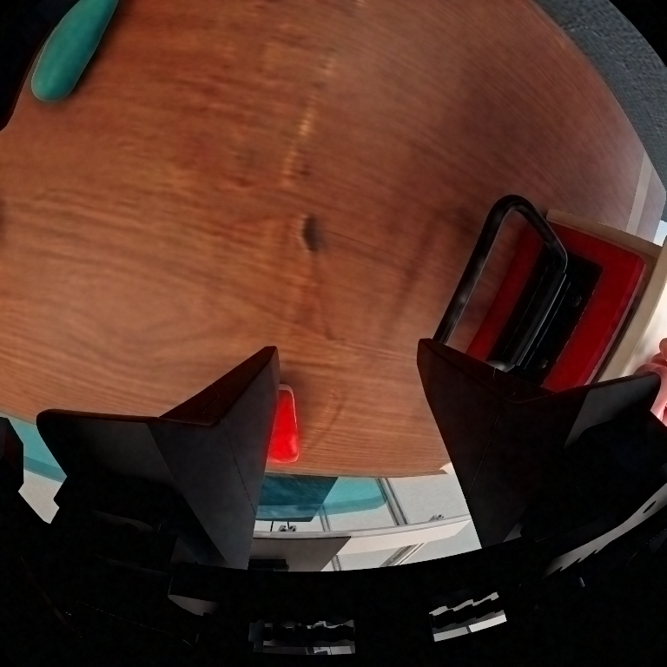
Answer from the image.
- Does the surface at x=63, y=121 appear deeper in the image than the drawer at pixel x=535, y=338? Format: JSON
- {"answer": false}
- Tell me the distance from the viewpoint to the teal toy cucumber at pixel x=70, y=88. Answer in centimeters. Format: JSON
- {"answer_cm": 7.5}
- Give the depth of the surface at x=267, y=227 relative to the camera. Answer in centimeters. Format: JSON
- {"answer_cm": 14.1}
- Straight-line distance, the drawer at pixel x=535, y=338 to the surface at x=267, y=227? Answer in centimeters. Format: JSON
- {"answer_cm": 15.3}
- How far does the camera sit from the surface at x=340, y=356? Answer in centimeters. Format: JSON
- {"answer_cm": 18.6}
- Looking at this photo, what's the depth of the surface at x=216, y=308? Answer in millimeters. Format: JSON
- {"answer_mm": 154}
